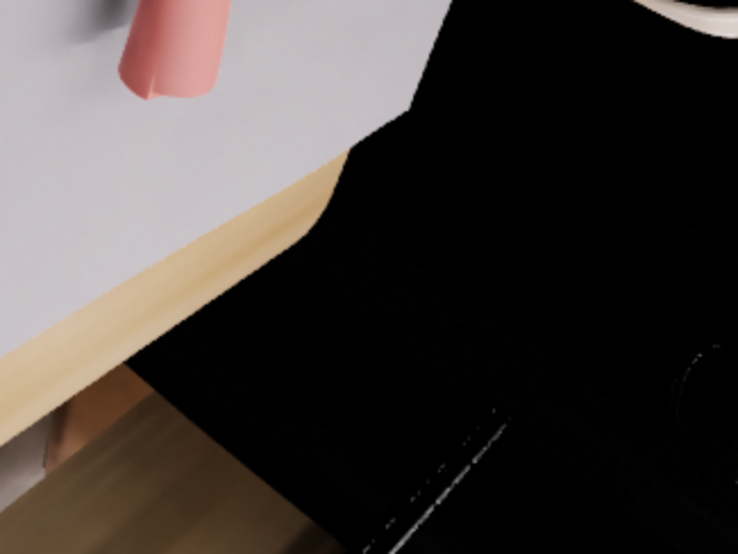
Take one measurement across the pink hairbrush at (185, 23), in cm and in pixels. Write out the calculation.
True size ≈ 2.8 cm
Opposite edges: (135, 13), (227, 32)
Apparent size = sqrt((227 - 135)^2 + (32 - 13)^2) = 94 px
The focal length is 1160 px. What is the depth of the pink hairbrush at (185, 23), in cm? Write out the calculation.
Depth = focal length * true size / apparent size = 1160 * 2.8 / 94 = 34.6 cm
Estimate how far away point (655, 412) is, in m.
1.731
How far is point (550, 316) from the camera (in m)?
1.820
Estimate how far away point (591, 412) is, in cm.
153.1
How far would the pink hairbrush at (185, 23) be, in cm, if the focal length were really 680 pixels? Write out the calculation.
Depth = focal length * true size / apparent size = 680 * 2.8 / 94 = 20.3 cm
